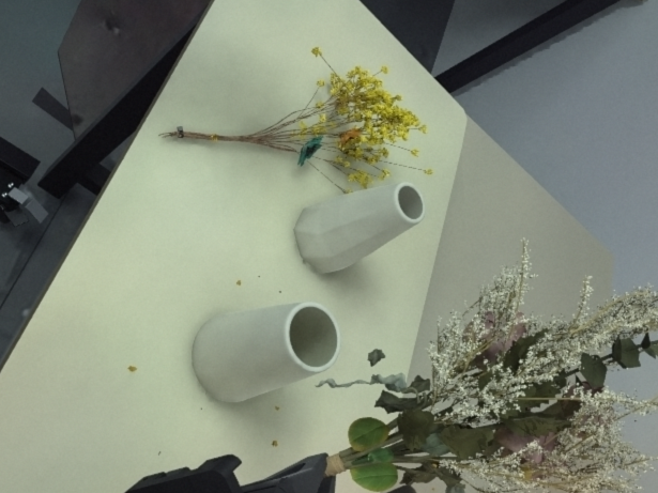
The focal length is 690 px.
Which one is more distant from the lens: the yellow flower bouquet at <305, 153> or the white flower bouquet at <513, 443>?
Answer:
the yellow flower bouquet
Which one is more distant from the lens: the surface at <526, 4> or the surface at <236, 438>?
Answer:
the surface at <526, 4>
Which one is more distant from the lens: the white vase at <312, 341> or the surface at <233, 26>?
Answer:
the surface at <233, 26>
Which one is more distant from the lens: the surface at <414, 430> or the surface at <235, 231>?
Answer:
the surface at <235, 231>
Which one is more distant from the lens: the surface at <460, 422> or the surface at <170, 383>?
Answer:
the surface at <170, 383>
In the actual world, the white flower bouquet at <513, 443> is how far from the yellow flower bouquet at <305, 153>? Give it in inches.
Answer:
about 16.4 inches
